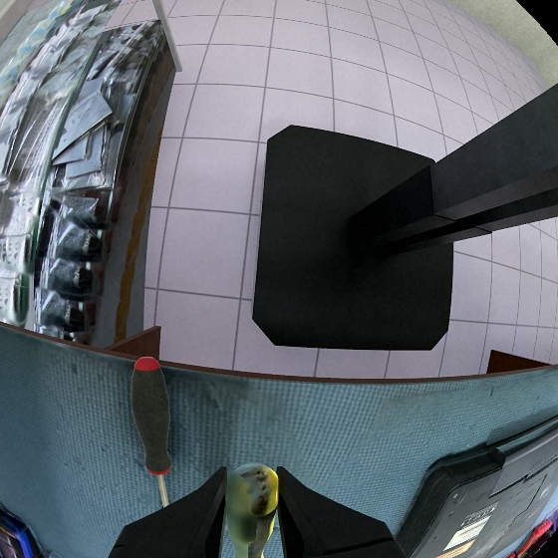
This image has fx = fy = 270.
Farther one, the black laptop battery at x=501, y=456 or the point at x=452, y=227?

the point at x=452, y=227

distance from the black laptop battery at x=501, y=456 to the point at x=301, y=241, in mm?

approximately 600 millimetres

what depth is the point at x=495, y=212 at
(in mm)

approximately 308 millimetres

